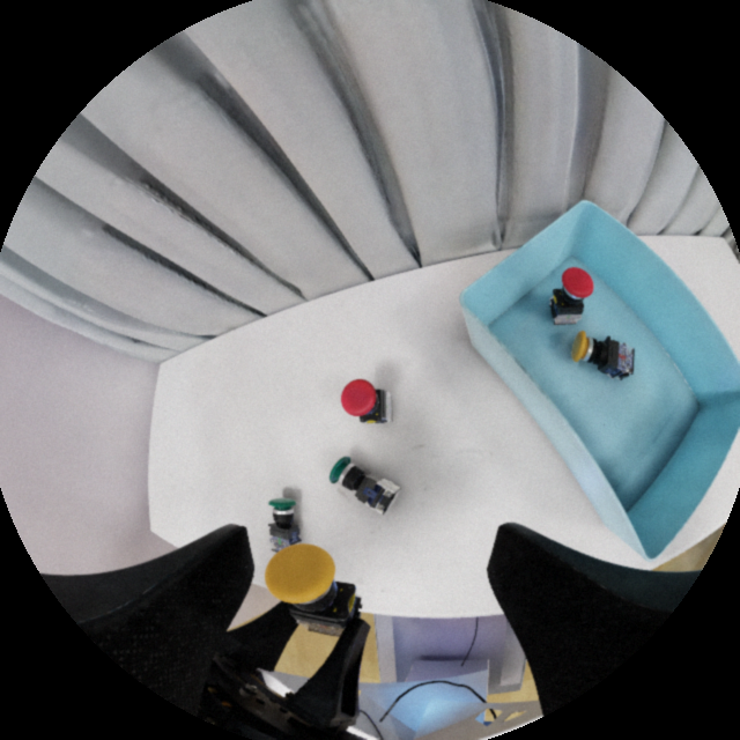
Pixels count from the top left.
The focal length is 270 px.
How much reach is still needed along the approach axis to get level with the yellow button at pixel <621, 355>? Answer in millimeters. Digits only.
143
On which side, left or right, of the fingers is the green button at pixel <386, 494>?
right
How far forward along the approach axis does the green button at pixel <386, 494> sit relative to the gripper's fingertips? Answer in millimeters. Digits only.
197
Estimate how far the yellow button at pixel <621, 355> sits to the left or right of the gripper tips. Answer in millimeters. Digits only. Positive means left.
-281
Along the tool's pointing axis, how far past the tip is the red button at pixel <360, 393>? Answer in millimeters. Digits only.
199
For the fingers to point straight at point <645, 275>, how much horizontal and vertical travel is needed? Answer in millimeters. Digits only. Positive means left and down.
(-326, -163)
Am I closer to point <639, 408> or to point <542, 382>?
point <542, 382>
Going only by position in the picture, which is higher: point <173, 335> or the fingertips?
point <173, 335>
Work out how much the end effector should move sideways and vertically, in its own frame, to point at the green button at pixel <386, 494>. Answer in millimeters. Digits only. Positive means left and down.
(-17, 85)
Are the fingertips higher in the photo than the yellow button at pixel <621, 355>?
no
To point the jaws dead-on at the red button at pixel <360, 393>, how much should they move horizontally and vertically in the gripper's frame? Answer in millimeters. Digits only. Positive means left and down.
(11, -25)
